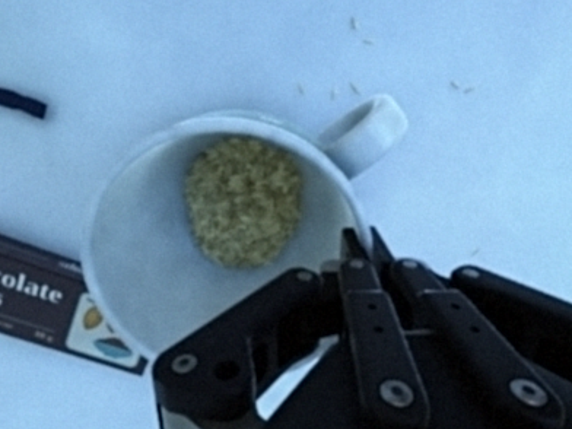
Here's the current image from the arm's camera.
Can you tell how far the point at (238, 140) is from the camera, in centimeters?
Approximately 19.9cm.
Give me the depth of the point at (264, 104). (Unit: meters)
Approximately 0.216m.
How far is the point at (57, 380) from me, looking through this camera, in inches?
Approximately 11.4in.
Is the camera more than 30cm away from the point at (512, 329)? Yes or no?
No.
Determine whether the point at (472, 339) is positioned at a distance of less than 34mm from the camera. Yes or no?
No.
